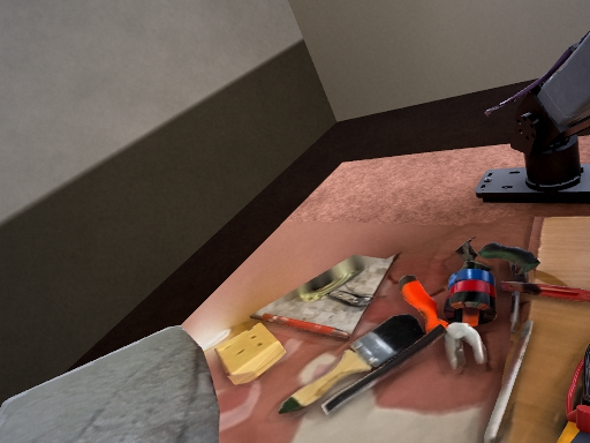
Prompt: camera to point x=129, y=395 distance pls
(A) 0.29 m (B) 0.48 m (C) 0.79 m
Response: B

Prompt: Please identify which of the yellow block seen at x=249, y=353 and the pliers seen at x=451, y=342 is nearest the camera.
(A) the yellow block (B) the pliers
Response: B

Prompt: So how far away from us is the long thin grey rod seen at x=491, y=429 in this picture?
(A) 0.32 m (B) 0.22 m
Response: A

Prompt: Please identify which of the long black strip seen at x=348, y=392 and point x=360, y=275 is nearest the camera.
(A) point x=360, y=275 (B) the long black strip seen at x=348, y=392
Response: B

Prompt: Work out how far the paint brush seen at x=372, y=343 is from the camera's viewpoint.
(A) 0.43 m (B) 0.91 m (C) 0.63 m (D) 0.30 m
Response: A

